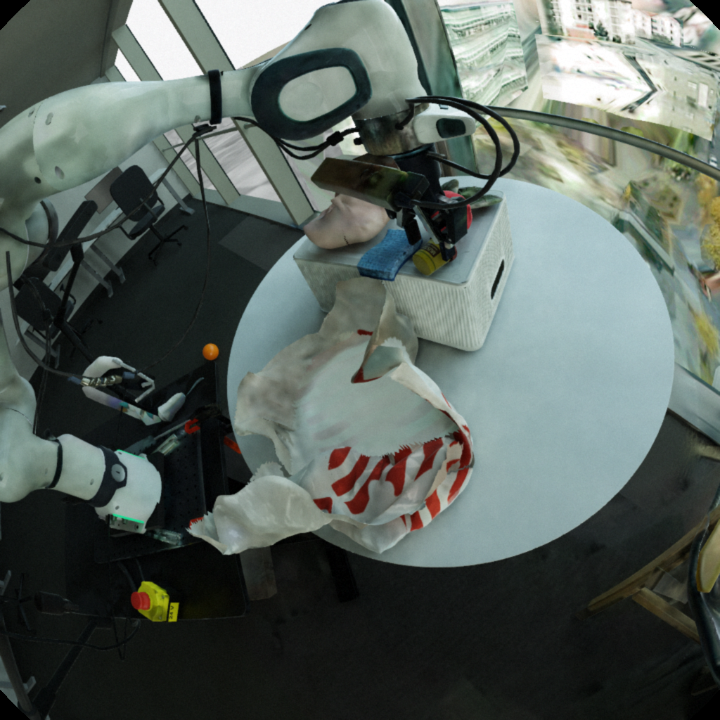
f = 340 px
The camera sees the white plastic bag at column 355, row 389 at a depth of 61.6 centimetres.
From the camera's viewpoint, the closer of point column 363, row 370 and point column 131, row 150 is point column 131, row 150.
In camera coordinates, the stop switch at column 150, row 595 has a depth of 44.7 centimetres.
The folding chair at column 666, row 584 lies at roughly 41.5 centimetres from the camera.
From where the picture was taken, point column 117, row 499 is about 49.2 centimetres away.
